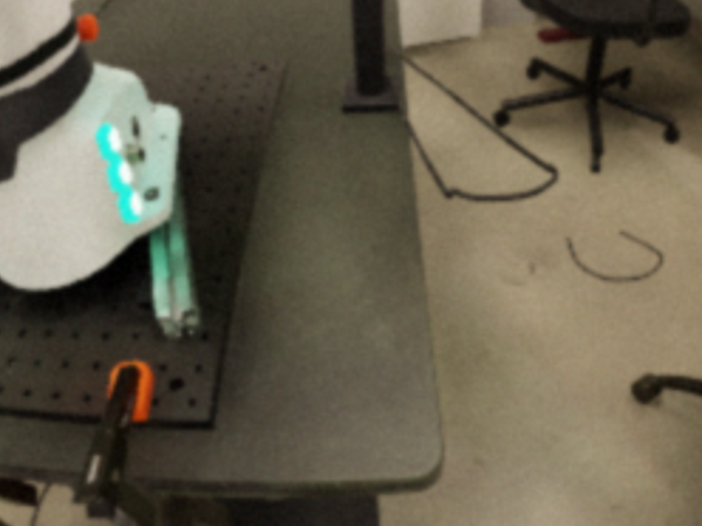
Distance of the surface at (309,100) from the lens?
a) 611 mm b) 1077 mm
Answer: a)
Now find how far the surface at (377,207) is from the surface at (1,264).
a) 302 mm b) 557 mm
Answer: a)
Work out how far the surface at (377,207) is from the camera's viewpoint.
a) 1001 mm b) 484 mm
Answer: b)
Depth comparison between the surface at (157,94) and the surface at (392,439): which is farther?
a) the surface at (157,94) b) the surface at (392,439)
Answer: a)
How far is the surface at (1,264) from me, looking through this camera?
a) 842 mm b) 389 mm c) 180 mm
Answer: b)
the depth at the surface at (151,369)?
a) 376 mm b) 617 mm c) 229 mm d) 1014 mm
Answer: a)
